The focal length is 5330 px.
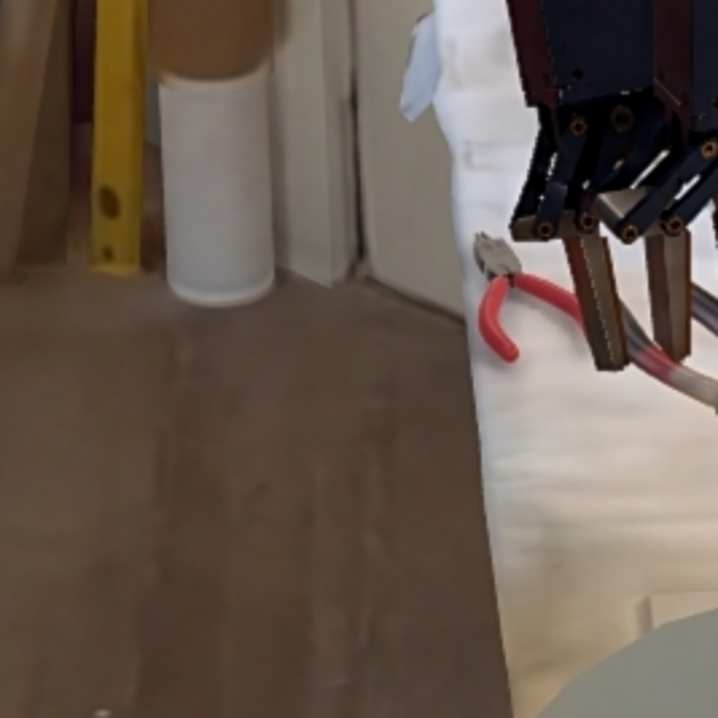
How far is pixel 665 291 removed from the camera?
202.6cm

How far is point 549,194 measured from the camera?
2111mm

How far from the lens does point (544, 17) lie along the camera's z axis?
210.4 cm

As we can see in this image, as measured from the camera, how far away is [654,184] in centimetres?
202.6

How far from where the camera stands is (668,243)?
201.4 centimetres

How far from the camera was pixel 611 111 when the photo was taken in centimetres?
211.7

